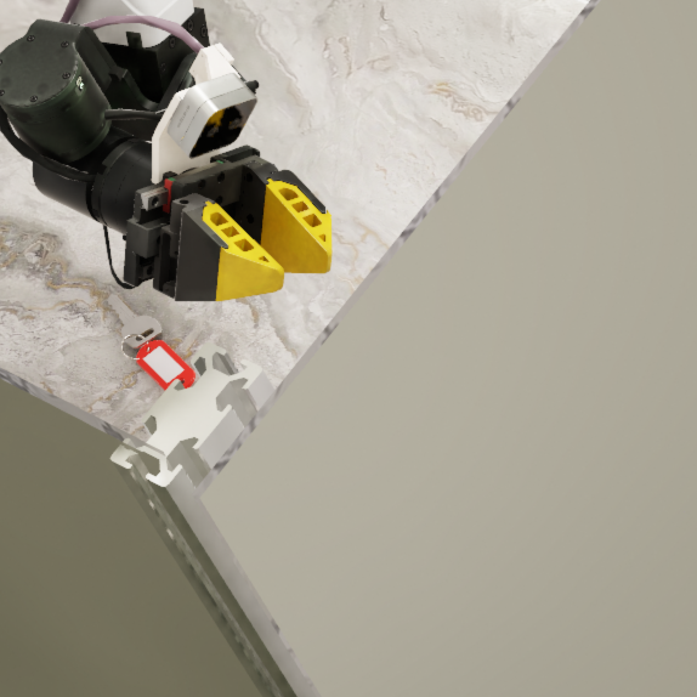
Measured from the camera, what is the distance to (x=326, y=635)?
6.366ft

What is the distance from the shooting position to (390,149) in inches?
125.66

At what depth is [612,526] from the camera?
2.066 meters

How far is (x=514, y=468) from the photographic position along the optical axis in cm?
199.7

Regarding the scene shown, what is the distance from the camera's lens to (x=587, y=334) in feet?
6.572

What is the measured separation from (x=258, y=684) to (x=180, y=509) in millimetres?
140

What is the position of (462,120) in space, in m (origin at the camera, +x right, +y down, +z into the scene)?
(0.071, -0.143, 3.186)

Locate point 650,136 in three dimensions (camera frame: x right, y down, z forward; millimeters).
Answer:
(119, -83, 1988)

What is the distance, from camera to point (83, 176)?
3.021m

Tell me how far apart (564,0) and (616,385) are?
1211mm

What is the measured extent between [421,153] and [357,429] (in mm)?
1281

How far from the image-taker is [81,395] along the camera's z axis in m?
3.154

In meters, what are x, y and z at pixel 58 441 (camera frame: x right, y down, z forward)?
(-0.111, 0.036, 1.932)

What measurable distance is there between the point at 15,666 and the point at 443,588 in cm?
32.1

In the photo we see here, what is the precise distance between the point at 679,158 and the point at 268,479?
24.1 cm

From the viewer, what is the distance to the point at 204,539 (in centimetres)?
189.0

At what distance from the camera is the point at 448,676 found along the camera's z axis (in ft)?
6.606

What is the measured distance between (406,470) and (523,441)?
72mm
